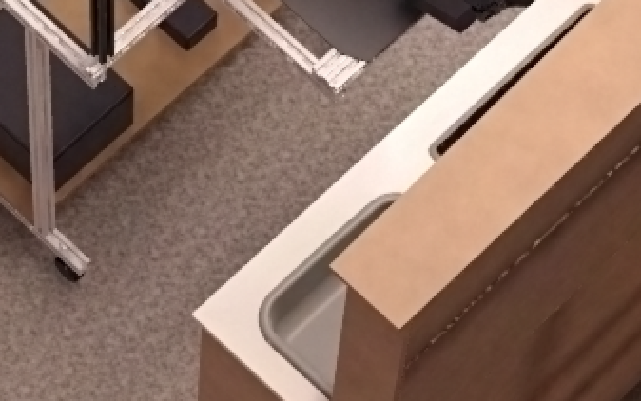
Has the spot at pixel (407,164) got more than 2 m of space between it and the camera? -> yes
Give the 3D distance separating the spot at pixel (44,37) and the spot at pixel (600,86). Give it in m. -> The Euclidean distance from the spot at pixel (44,37) to the spot at pixel (600,86) measures 0.78 m.
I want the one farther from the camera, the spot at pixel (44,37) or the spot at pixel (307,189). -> Depth comparison of the spot at pixel (44,37) and the spot at pixel (307,189): the farther is the spot at pixel (307,189).
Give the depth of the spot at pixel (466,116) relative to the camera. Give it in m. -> The distance between the lens and the spot at pixel (466,116) is 4.36 m.
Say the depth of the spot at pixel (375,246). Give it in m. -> The distance from the camera to the spot at pixel (375,246) comes out to 3.82 m.
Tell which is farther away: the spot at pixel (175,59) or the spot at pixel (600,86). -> Seen from the camera, of the spot at pixel (175,59) and the spot at pixel (600,86) the further one is the spot at pixel (175,59).
